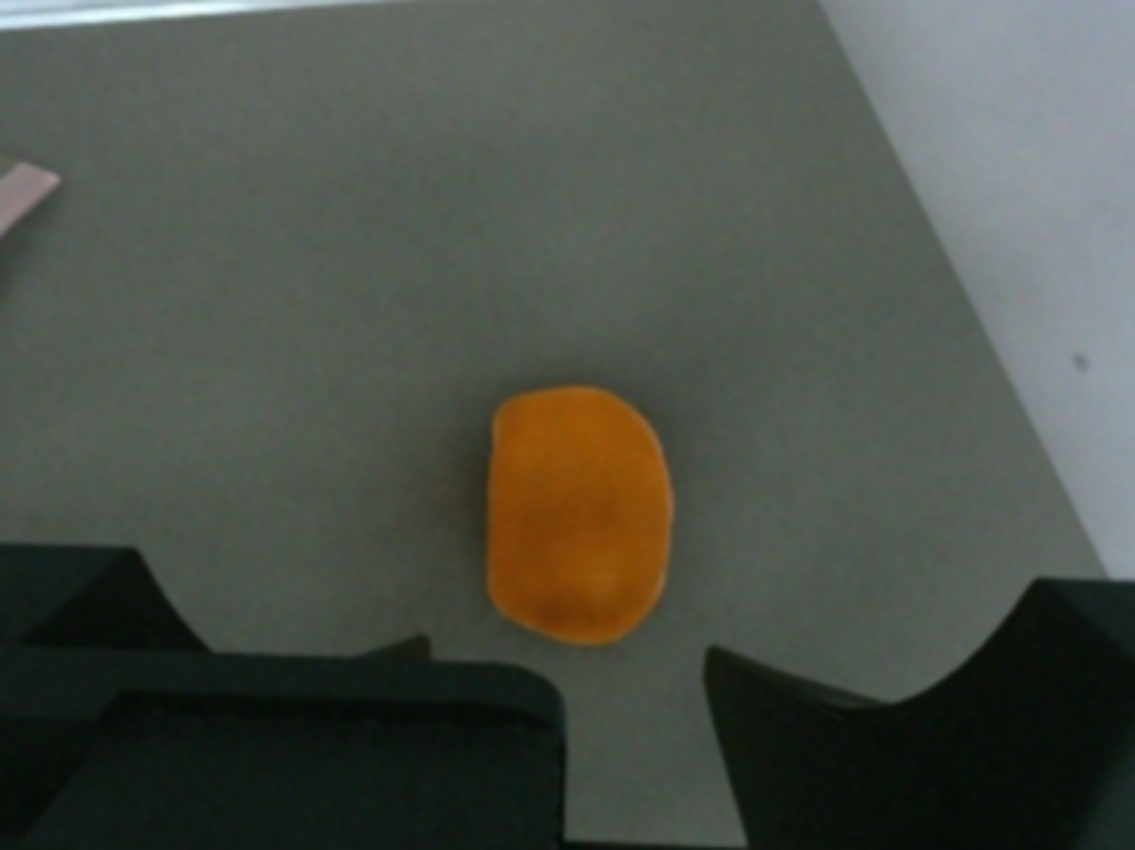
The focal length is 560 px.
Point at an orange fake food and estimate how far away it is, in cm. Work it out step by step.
Pixel: (568, 469)
Edge pixels: (580, 387), (580, 643)
Size in pixels = 643 - 387 = 256 px
Actual size ≈ 8.4 cm
Distance = focal length · actual size / size in pixels = 560 · 8.4 / 256 = 18.4 cm
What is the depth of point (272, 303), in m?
0.230
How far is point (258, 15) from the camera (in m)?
0.262
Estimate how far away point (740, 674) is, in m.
0.119
